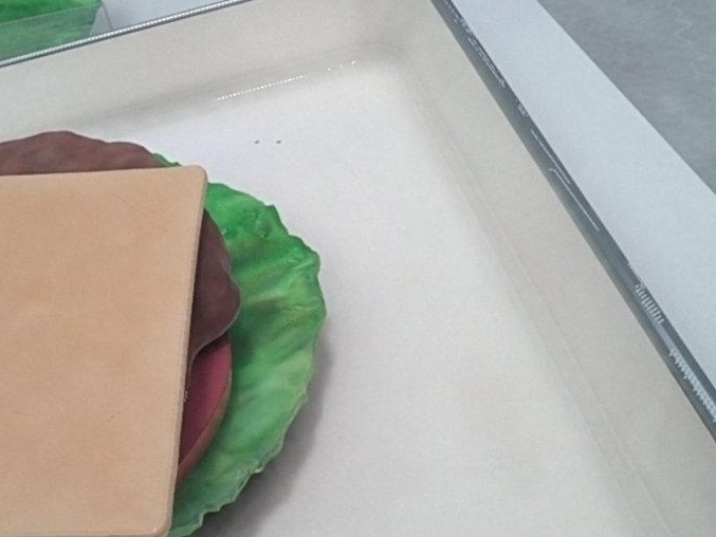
(1) What's the straight distance from point (490, 304) over to the cheese slice @ (3, 312)?
Solution: about 10.6cm
(2) I want to know how far the cheese slice @ (3, 312) is from the camera.
Solution: about 21.0cm
(3) Estimate how far from the lens point (490, 304) is.
Solution: about 26.7cm
(4) Work out how far point (443, 261) is from point (440, 127).
Solution: about 5.2cm
(5) Estimate the distance between the camera and point (354, 276).
Solution: about 28.3cm
